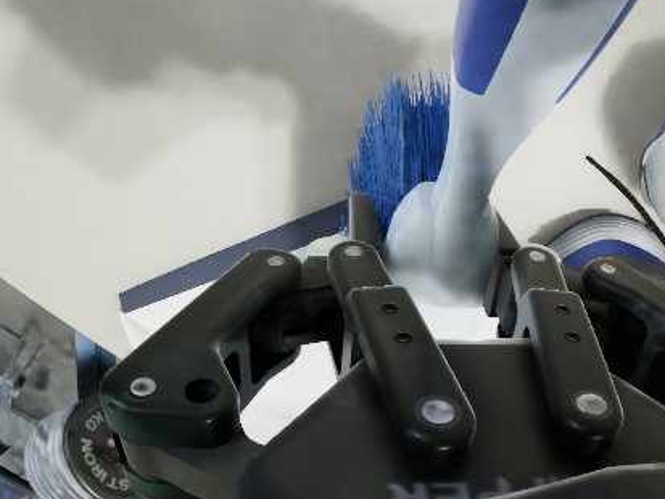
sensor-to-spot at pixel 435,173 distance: 5.4 inches.
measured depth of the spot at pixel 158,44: 8.3 inches.
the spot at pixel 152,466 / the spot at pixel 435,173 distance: 3.9 inches.
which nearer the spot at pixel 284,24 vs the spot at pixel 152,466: The spot at pixel 152,466.
